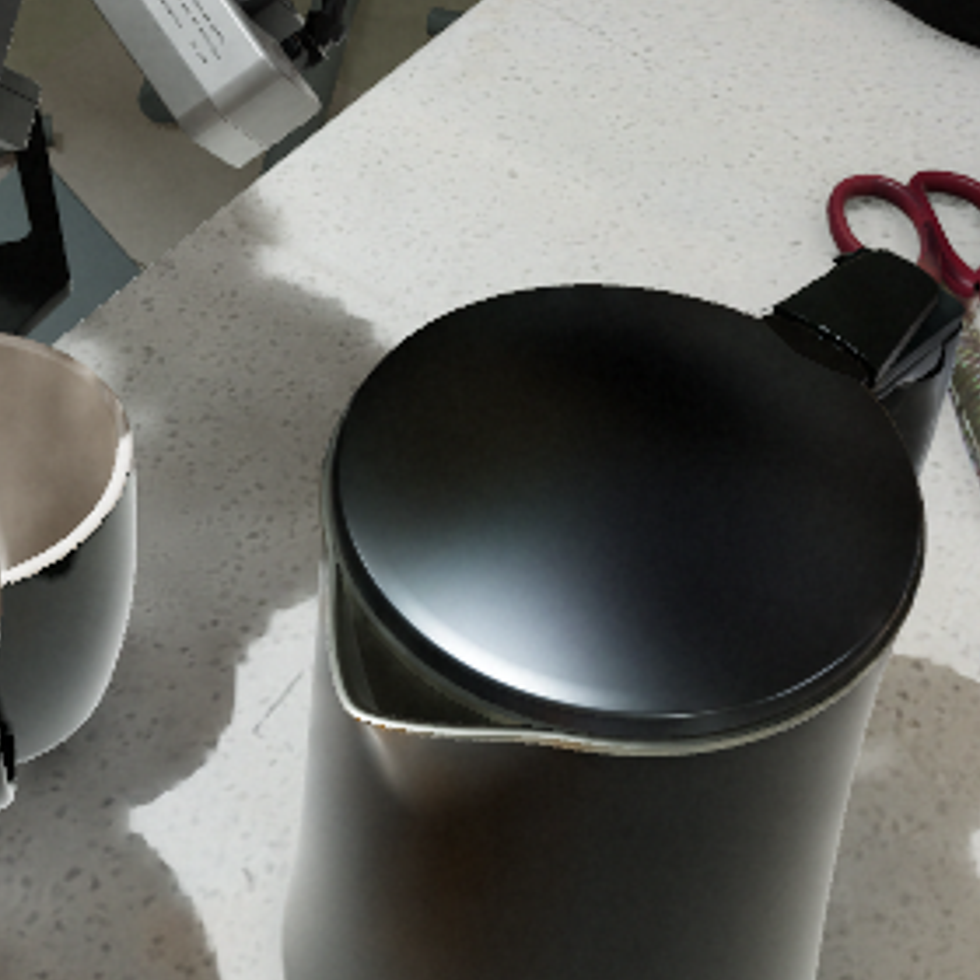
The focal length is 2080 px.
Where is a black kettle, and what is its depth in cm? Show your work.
Location: (533, 775)
Edges: (315, 657), (860, 744)
Apparent span = sqrt((860 - 315)**2 + (744 - 657)**2) = 552 px
Actual span ~ 11.1 cm
Depth = focal length * actual span / apparent span = 2080 * 11.1 / 552 = 41.8 cm
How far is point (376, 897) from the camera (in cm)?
44.2
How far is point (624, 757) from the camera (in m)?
0.376
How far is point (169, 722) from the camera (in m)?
0.583
